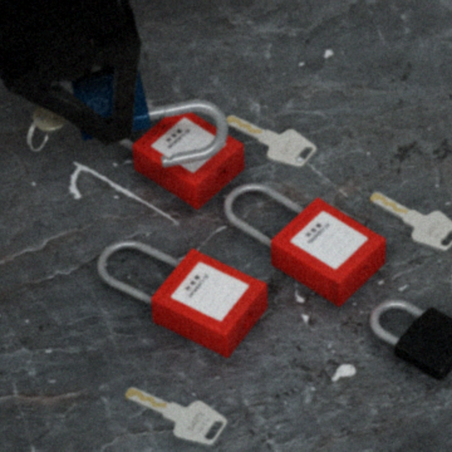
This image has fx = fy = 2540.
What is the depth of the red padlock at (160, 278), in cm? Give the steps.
Actual span: about 8.8 cm
Opposite edges: (103, 251), (254, 324)
Apparent span = sqrt((254 - 103)^2 + (324 - 251)^2) = 168 px
Depth = focal length * actual span / apparent span = 2540 * 8.8 / 168 = 133.0 cm
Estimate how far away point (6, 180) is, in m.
1.333
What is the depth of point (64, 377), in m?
1.250
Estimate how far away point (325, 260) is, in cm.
127.0
